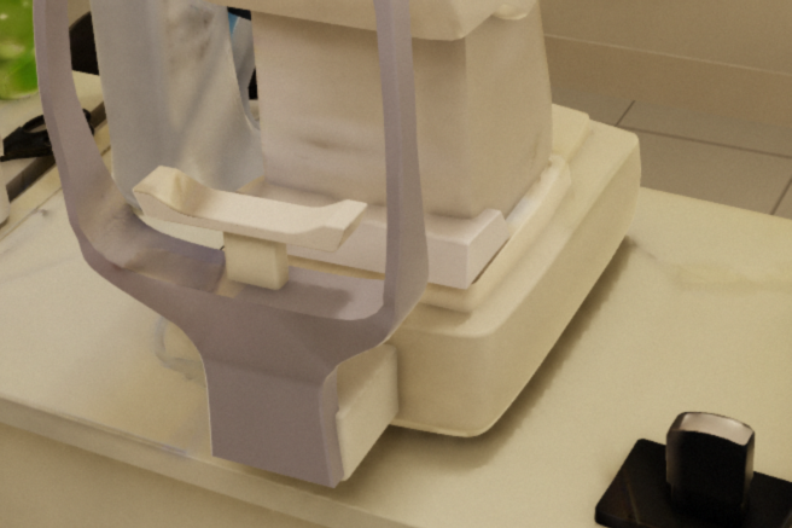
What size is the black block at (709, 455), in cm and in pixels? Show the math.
Physical size ≈ 7.8 cm
Edge pixels: (705, 520), (712, 413)
Size in pixels = √((712 - 705)² + (520 - 413)²) = 107 px
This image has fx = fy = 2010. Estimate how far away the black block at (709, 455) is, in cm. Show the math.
Distance = focal length · physical size / size in pixels = 2010 · 7.8 / 107 = 146.5 cm
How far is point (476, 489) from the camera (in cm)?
145.6
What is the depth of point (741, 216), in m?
1.743
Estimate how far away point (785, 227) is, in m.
1.725
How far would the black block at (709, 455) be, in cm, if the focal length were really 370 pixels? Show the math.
Distance = focal length · physical size / size in pixels = 370 · 7.8 / 107 = 27.0 cm
